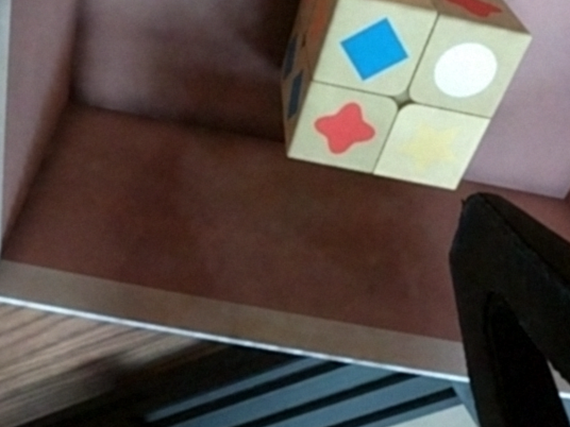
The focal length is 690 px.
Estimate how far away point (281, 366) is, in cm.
28.4
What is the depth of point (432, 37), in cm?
16.7
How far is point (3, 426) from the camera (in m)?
0.342
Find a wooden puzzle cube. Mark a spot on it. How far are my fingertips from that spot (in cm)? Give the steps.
Where the fingertips would meet: at (204, 219), depth ≈ 10.0 cm
Wooden puzzle cube: at (395, 21), depth ≈ 16.6 cm
Forward = object depth - fingertip depth = 16.6 - 10.0 = 6.6 cm
Right of the fingertips ≈ 4.4 cm
Down from the fingertips ≈ -3.8 cm
Total distance = √(forward² + right² + down²) = √(6.6² + 4.4² + (-3.8)²) = 8.8 cm
